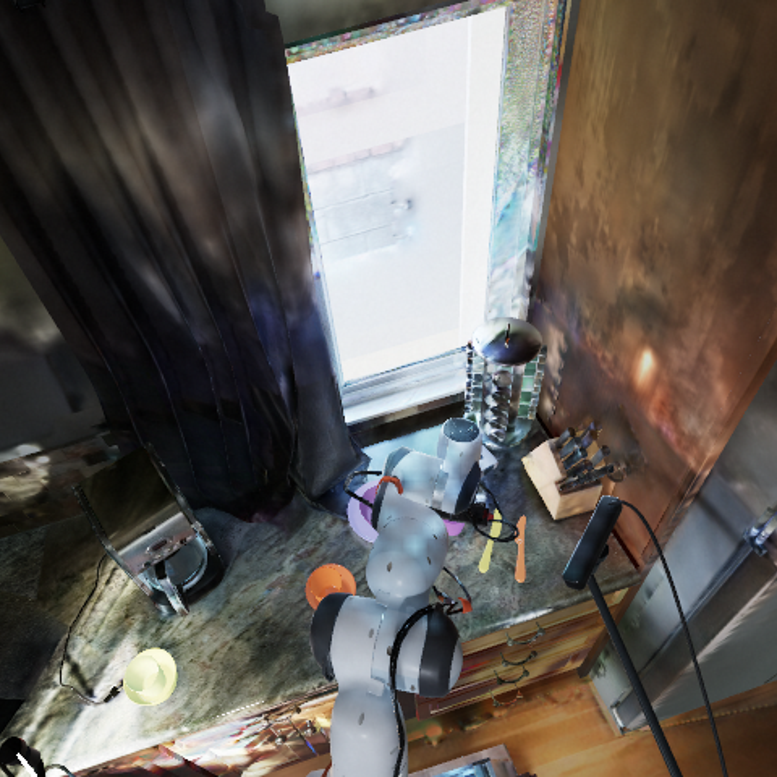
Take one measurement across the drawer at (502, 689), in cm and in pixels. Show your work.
True size ≈ 56.0 cm
Opposite edges: (416, 717), (581, 665)
Size in the image = √((581 − 416)² + (717 − 665)²) = 173 px
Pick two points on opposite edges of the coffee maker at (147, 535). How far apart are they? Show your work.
True size ≈ 19.0 cm
Opposite edges: (111, 558), (190, 509)
Size in the image = √((190 − 111)² + (558 − 509)²) = 93 px
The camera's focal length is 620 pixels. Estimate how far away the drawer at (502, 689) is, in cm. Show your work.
Distance from the camera = focal length × true size / size in the image = 620 × 56.0 / 173 = 200.7 cm
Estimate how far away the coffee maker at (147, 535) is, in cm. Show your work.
Distance from the camera = focal length × true size / size in the image = 620 × 19.0 / 93 = 126.7 cm
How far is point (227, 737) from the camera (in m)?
1.53
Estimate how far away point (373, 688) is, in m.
0.84
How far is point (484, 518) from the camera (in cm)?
126.2
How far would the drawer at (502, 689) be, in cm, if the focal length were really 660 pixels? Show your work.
Distance from the camera = focal length × true size / size in the image = 660 × 56.0 / 173 = 213.6 cm
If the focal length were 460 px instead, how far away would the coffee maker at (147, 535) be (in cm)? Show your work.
Distance from the camera = focal length × true size / size in the image = 460 × 19.0 / 93 = 94.0 cm
